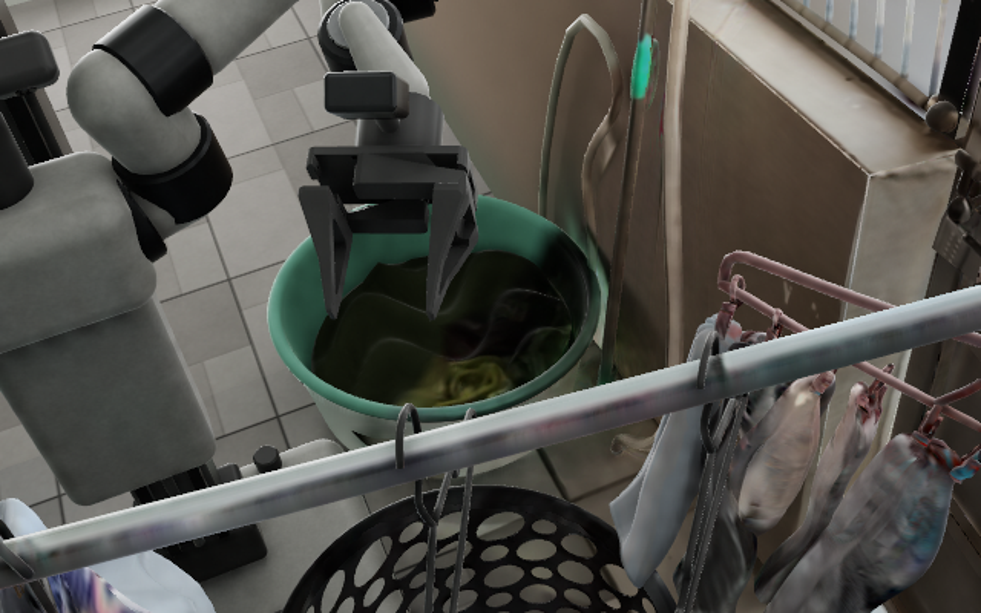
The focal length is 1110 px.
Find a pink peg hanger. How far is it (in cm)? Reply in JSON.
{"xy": [845, 296], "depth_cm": 72.5}
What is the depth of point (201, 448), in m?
1.240
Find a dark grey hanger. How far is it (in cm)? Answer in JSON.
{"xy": [710, 446], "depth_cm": 62.1}
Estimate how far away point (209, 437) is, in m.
1.245
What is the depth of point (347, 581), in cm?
123.3
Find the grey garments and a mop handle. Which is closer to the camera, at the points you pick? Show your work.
Grey garments: at (837, 557), depth: about 84.5 cm
Mop handle: at (643, 94), depth: about 133.1 cm
Depths: 84.5 < 133.1
Closer to the camera: grey garments
